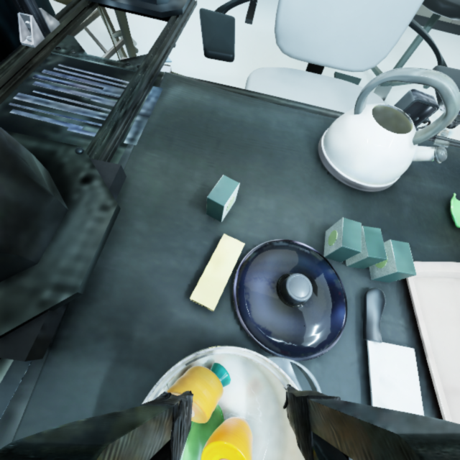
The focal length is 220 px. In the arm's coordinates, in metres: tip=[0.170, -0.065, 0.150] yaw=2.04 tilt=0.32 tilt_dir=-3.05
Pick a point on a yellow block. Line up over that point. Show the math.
Yellow block: at (215, 269)
Where the gripper would land: (223, 372)
Offset right in the picture ≈ -0.008 m
Offset up in the picture ≈ 0.087 m
Picture right, in the arm's axes = (cos(yaw), sin(yaw)) = (cos(2.04), sin(2.04)) = (-0.452, 0.892)
Picture up, in the arm's axes = (-sin(yaw), cos(yaw)) = (-0.892, -0.452)
Move = offset right × picture right + offset up × picture up = -0.008 × (-0.452, 0.892) + 0.087 × (-0.892, -0.452) = (-0.074, -0.046) m
Target = tip + move = (0.170, -0.065) + (-0.074, -0.046) = (0.096, -0.111) m
Length of the move = √((-0.074)² + (-0.046)²) = 0.087 m
Lined up before the move (within 0.02 m)? 0.087 ≥ 0.02, so no
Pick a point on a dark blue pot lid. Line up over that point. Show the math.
Dark blue pot lid: at (287, 296)
Where the gripper would land: (223, 372)
Offset right in the picture ≈ 0.061 m
Offset up in the picture ≈ 0.060 m
Picture right, in the arm's axes = (cos(yaw), sin(yaw)) = (cos(2.04), sin(2.04)) = (-0.452, 0.892)
Picture up, in the arm's axes = (-sin(yaw), cos(yaw)) = (-0.892, -0.452)
Move = offset right × picture right + offset up × picture up = 0.061 × (-0.452, 0.892) + 0.060 × (-0.892, -0.452) = (-0.081, 0.027) m
Target = tip + move = (0.170, -0.065) + (-0.081, 0.027) = (0.089, -0.038) m
Length of the move = √((-0.081)² + 0.027²) = 0.085 m
Lined up before the move (within 0.02 m)? 0.085 ≥ 0.02, so no
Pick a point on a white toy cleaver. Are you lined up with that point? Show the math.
White toy cleaver: at (402, 380)
Where the gripper would land: (223, 372)
Offset right in the picture ≈ 0.169 m
Offset up in the picture ≈ -0.011 m
Picture right, in the arm's axes = (cos(yaw), sin(yaw)) = (cos(2.04), sin(2.04)) = (-0.452, 0.892)
Picture up, in the arm's axes = (-sin(yaw), cos(yaw)) = (-0.892, -0.452)
Move = offset right × picture right + offset up × picture up = 0.169 × (-0.452, 0.892) + (-0.011) × (-0.892, -0.452) = (-0.067, 0.156) m
Target = tip + move = (0.170, -0.065) + (-0.067, 0.156) = (0.103, 0.091) m
Length of the move = √((-0.067)² + 0.156²) = 0.170 m
Lined up (within 0.02 m)? 0.170 ≥ 0.02, so no
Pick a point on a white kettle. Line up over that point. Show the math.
White kettle: at (372, 149)
Where the gripper would land: (223, 372)
Offset right in the picture ≈ 0.177 m
Offset up in the picture ≈ 0.231 m
Picture right, in the arm's axes = (cos(yaw), sin(yaw)) = (cos(2.04), sin(2.04)) = (-0.452, 0.892)
Picture up, in the arm's axes = (-sin(yaw), cos(yaw)) = (-0.892, -0.452)
Move = offset right × picture right + offset up × picture up = 0.177 × (-0.452, 0.892) + 0.231 × (-0.892, -0.452) = (-0.286, 0.053) m
Target = tip + move = (0.170, -0.065) + (-0.286, 0.053) = (-0.116, -0.012) m
Length of the move = √((-0.286)² + 0.053²) = 0.291 m
Lined up before the move (within 0.02 m)? 0.291 ≥ 0.02, so no
